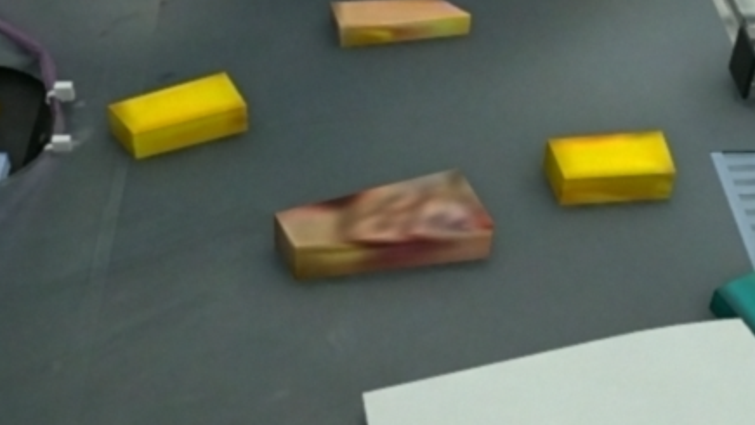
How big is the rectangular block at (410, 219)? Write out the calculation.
Physical span ~ 9.7 cm
Edge pixels: (274, 236), (485, 211)
Span in the image = sqrt((485 - 274)**2 + (236 - 211)**2) = 212 px
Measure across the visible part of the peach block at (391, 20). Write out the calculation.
Physical span ~ 8.0 cm
Edge pixels: (331, 24), (470, 16)
Span in the image = sqrt((470 - 331)**2 + (24 - 16)**2) = 139 px
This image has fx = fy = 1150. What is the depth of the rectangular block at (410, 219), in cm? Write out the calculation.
Distance from the camera = focal length * physical span / span in the image = 1150 * 9.7 / 212 = 52.6 cm
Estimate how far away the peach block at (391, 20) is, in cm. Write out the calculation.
Distance from the camera = focal length * physical span / span in the image = 1150 * 8.0 / 139 = 66.2 cm
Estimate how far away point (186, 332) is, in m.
0.487
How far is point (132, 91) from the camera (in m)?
0.604
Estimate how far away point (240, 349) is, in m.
0.484
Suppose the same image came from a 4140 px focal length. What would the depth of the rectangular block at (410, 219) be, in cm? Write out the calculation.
Distance from the camera = focal length * physical span / span in the image = 4140 * 9.7 / 212 = 189.4 cm
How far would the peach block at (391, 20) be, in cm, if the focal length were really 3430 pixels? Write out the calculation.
Distance from the camera = focal length * physical span / span in the image = 3430 * 8.0 / 139 = 197.4 cm
